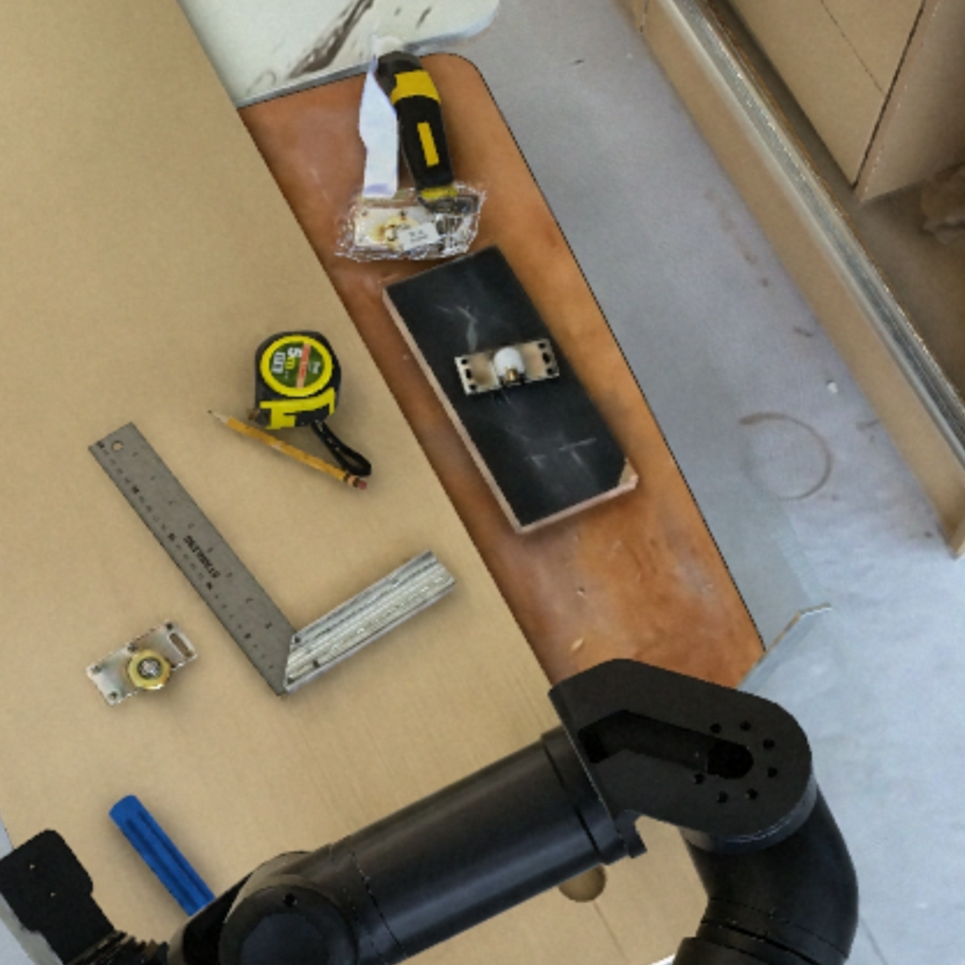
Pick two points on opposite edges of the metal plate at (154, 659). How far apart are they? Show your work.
True span ≈ 7.5 cm
Opposite edges: (99, 691), (187, 639)
Apparent span = √((187 − 99)² + (691 − 639)²) = 102 px
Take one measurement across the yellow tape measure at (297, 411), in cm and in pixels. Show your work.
True span ≈ 6.5 cm
Opposite edges: (258, 424), (338, 399)
Apparent span = √((338 − 258)² + (424 − 399)²) = 84 px
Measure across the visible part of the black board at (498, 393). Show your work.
True span ≈ 10.6 cm
Opposite edges: (452, 420), (565, 355)
Apparent span = √((565 − 452)² + (420 − 355)²) = 130 px
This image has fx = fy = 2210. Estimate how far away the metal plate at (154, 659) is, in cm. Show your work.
Depth = focal length × true span / apparent span = 2210 × 7.5 / 102 = 162.5 cm
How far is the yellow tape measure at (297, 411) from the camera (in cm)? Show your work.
Depth = focal length × true span / apparent span = 2210 × 6.5 / 84 = 171.0 cm
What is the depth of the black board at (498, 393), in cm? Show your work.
Depth = focal length × true span / apparent span = 2210 × 10.6 / 130 = 180.2 cm
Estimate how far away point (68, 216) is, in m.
1.810
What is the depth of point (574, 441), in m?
1.709
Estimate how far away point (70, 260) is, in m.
1.789
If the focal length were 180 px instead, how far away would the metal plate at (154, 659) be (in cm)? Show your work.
Depth = focal length × true span / apparent span = 180 × 7.5 / 102 = 13.2 cm
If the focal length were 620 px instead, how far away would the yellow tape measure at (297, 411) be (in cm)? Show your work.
Depth = focal length × true span / apparent span = 620 × 6.5 / 84 = 48.0 cm
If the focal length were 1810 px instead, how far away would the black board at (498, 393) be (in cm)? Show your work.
Depth = focal length × true span / apparent span = 1810 × 10.6 / 130 = 147.6 cm
